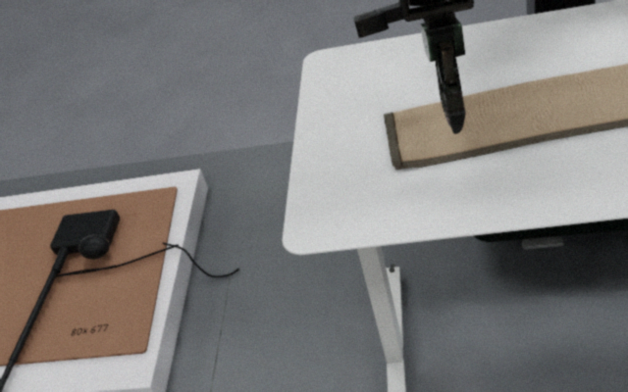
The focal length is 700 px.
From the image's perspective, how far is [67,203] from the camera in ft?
8.01

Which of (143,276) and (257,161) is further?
(257,161)

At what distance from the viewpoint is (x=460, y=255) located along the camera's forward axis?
79.93 inches

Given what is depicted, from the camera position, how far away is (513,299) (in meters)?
1.88

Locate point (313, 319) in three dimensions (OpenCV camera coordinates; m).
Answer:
(-0.001, 0.351, 1.971)

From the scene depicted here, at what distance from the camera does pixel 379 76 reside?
138.0 cm

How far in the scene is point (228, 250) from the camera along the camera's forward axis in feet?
7.38

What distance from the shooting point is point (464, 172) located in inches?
44.13

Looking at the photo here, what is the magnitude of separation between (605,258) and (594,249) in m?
0.04

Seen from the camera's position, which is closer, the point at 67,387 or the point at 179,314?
the point at 67,387

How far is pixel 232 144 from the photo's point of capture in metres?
2.67

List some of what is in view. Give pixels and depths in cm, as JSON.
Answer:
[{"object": "long brown strip", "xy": [565, 102], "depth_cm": 118.9}, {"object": "black equipment", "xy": [102, 229], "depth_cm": 221.2}]

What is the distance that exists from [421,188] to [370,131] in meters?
0.19

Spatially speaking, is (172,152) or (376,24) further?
(172,152)

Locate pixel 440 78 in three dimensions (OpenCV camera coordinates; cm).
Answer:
(20.2, -18.8, 111.7)

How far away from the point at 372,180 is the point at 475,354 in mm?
821

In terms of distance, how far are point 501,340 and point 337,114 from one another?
2.740ft

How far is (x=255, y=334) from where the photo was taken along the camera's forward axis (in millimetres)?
1976
